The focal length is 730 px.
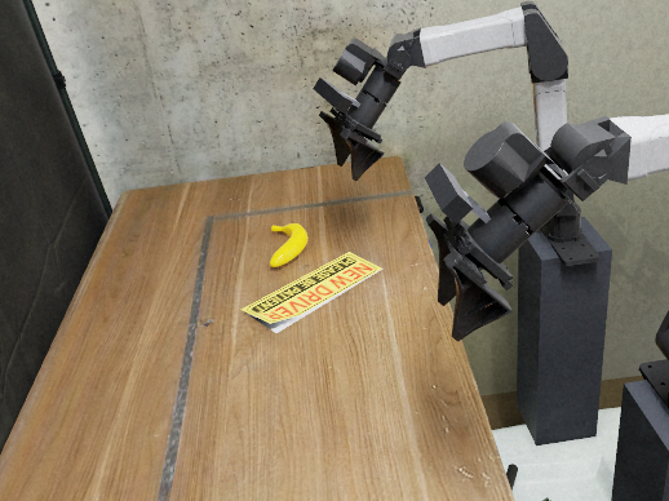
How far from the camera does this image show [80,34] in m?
1.706

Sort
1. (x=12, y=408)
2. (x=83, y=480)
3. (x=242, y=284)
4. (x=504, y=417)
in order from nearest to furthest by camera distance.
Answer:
1. (x=83, y=480)
2. (x=12, y=408)
3. (x=242, y=284)
4. (x=504, y=417)

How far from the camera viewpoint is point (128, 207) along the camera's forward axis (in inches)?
71.49

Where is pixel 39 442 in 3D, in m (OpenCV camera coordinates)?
(-0.453, 0.294, 1.127)

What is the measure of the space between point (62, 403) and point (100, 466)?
0.589 ft

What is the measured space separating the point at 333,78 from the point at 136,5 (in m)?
0.491

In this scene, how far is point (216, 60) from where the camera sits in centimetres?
175.1

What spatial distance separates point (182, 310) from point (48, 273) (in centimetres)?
28.2

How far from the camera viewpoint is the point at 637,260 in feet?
6.881

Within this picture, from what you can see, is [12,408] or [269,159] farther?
[269,159]

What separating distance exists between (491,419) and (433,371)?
3.813 feet

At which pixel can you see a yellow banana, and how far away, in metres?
[296,238], 1.511 metres

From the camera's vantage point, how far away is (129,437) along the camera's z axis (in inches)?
43.82

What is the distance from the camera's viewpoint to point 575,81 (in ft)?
5.982

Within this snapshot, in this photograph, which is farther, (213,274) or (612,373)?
(612,373)

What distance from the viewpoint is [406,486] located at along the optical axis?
971 millimetres

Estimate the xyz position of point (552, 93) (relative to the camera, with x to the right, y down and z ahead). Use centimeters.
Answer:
(38.7, -27.9, 128.5)

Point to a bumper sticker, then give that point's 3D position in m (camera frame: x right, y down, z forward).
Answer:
(351, 264), at (0.035, 0.027, 1.457)

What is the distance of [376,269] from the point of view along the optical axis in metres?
1.430
